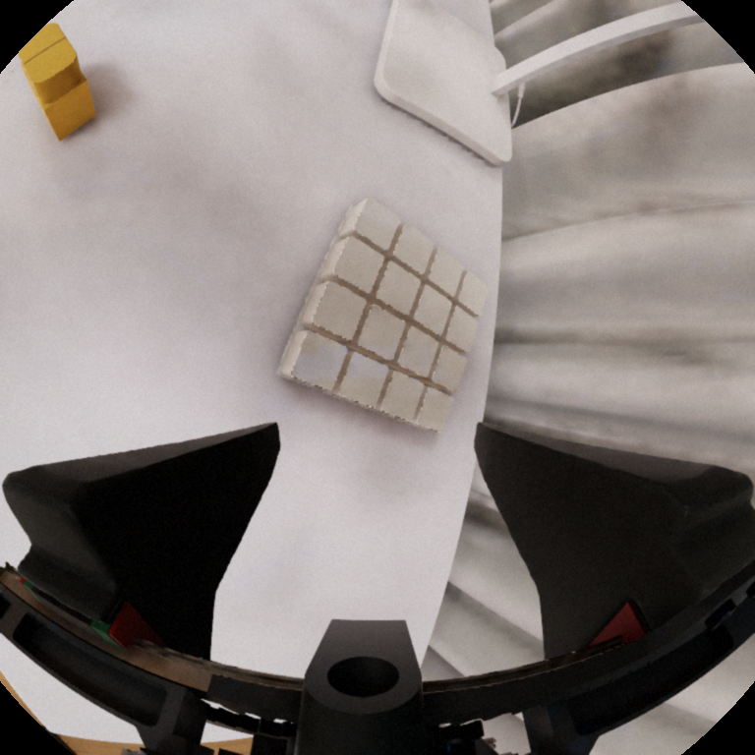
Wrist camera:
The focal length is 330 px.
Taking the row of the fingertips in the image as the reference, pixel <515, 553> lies below it.
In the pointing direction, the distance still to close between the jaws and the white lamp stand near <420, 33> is 21.1 cm.
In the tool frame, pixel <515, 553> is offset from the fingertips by 16.8 cm right, 26.5 cm down and 14.6 cm forward.
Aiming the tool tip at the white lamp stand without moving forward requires 4.3 cm right and 29.9 cm up.
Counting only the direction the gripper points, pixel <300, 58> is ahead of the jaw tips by 15.2 cm.
